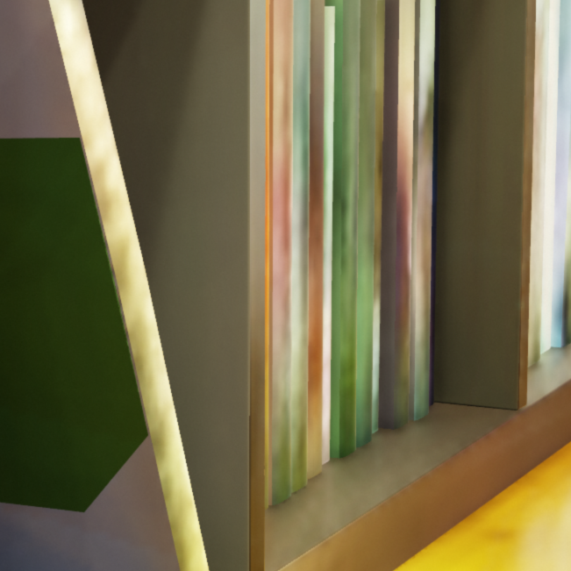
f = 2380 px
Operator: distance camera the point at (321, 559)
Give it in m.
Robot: 1.064 m
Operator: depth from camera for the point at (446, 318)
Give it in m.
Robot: 1.323 m
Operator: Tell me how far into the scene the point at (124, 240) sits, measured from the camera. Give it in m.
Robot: 0.875 m
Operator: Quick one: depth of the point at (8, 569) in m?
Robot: 0.965 m
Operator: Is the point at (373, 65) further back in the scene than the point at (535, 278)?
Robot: nope
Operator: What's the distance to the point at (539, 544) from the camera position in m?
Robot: 1.199 m
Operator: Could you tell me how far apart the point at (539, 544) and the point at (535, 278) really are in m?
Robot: 0.263 m
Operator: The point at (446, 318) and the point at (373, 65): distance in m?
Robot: 0.180 m
